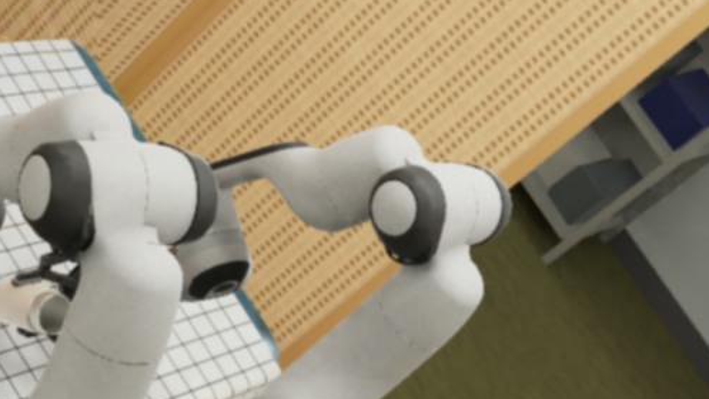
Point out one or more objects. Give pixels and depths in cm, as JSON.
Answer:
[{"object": "tumbler", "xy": [47, 315], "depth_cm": 234.5}]

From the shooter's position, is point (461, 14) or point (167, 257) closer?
point (167, 257)

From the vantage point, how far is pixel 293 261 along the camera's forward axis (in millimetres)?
3515

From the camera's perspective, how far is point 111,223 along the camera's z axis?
68.38 inches

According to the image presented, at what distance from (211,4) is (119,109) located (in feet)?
5.421

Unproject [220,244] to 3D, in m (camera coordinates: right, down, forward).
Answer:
(-0.184, 0.062, 2.347)

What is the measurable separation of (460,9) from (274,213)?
60.2 cm

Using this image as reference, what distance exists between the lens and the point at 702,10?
3.002m

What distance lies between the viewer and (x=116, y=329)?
68.07 inches

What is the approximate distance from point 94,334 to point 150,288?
76 mm

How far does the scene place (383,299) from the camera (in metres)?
2.150

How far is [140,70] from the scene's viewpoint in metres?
3.590

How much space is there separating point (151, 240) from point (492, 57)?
61.21 inches

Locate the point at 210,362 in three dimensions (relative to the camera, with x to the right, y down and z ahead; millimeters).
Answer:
(-230, 261, 2723)

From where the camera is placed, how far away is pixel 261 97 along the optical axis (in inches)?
136.66

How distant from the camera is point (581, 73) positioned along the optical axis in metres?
3.136

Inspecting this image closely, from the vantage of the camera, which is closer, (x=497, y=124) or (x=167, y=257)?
(x=167, y=257)

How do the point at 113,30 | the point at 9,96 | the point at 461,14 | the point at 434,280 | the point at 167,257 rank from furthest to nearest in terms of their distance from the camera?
the point at 113,30 → the point at 461,14 → the point at 9,96 → the point at 434,280 → the point at 167,257
